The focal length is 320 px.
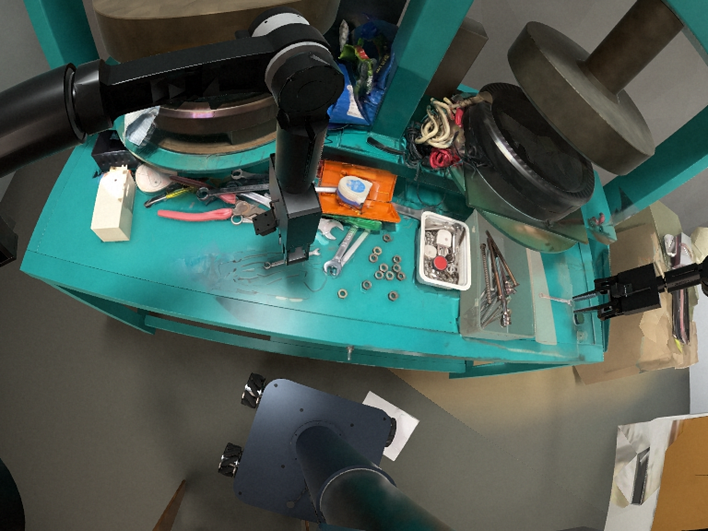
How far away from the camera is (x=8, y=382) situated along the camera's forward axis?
2.949ft

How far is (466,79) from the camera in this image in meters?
1.51

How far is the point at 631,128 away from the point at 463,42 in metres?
0.38

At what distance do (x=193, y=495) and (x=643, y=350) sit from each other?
2275 mm

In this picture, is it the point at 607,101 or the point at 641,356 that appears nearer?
the point at 607,101

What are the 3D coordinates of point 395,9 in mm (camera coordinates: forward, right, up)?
(609, 99, 616)

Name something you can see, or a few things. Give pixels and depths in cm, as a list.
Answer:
- white box [112, 183]: 50.6 cm
- pink handled pliers [240, 210]: 59.9 cm

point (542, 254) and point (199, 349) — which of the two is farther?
point (199, 349)

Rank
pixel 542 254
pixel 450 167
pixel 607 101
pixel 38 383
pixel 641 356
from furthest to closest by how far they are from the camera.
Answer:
pixel 641 356 > pixel 38 383 > pixel 542 254 > pixel 450 167 > pixel 607 101

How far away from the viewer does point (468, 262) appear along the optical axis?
647 millimetres

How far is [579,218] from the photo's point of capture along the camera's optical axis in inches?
26.21

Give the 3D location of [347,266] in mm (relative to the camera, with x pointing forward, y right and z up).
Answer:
(631, -13, -3)

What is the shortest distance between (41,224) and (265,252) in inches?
21.95

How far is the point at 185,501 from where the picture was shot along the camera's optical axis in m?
1.01

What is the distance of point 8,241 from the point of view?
0.20m

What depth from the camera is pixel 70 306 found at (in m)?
1.15

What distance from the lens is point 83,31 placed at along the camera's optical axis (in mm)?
407

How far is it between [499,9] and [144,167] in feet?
5.16
